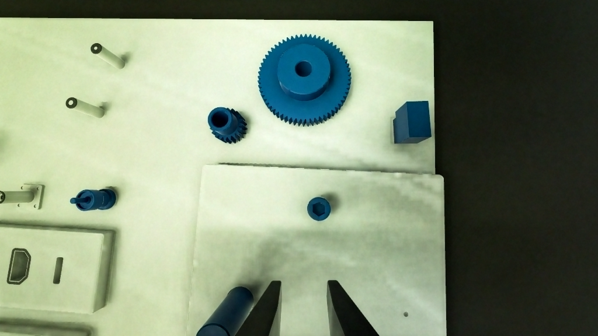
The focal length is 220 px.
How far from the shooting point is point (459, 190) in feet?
0.49

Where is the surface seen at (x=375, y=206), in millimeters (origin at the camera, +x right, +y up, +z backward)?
(46, -23, -131)

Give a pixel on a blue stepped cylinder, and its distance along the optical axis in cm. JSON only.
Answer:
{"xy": [107, 199], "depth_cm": 14.9}

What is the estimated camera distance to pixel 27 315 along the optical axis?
0.486ft

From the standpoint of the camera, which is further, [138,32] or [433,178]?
[138,32]

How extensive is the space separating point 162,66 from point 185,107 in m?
0.04

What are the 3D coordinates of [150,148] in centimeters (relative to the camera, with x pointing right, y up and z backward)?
(-10.6, 1.4, -15.6)

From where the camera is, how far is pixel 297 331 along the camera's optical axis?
0.413ft

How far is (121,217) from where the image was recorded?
0.15 m

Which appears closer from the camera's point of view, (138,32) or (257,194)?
(257,194)

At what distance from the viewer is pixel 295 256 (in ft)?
0.43

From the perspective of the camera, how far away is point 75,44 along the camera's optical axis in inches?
6.63

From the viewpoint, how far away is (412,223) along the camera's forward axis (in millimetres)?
129

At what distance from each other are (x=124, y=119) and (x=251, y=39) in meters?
0.11

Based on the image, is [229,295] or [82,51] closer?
[229,295]

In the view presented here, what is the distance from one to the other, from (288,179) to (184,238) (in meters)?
0.08

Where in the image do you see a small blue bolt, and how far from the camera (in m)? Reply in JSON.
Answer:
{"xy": [319, 210], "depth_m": 0.122}

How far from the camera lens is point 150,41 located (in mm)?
165

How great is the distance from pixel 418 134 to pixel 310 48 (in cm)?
8.3
